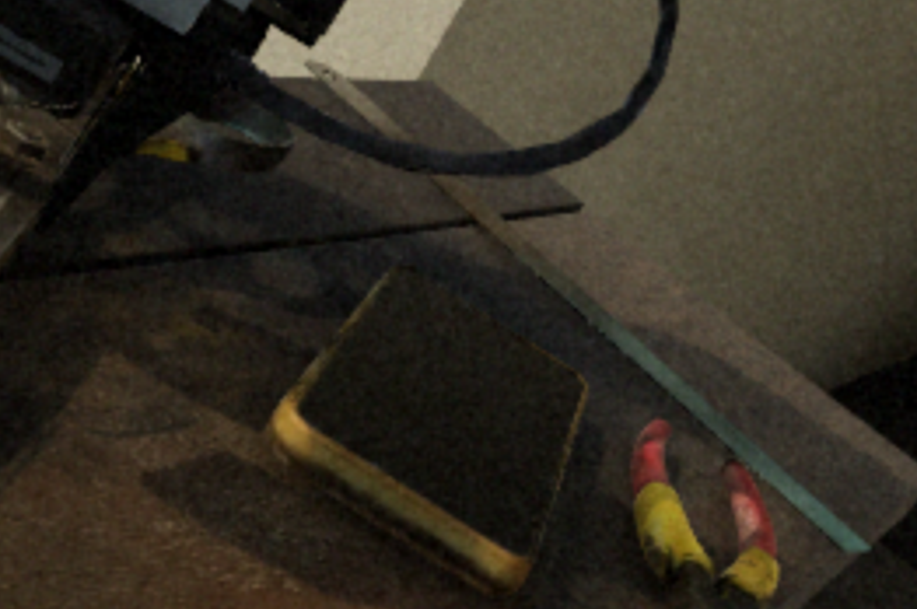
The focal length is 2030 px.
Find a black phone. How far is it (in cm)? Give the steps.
Pixel: (460, 425)
Edge pixels: (324, 350), (556, 499)
Size in the image = √((556 - 324)² + (499 - 350)²) = 276 px
Real size ≈ 7.7 cm
Depth = focal length · real size / size in the image = 2030 · 7.7 / 276 = 56.6 cm
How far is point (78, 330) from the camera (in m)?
0.529
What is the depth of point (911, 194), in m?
2.247
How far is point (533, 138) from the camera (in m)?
1.213
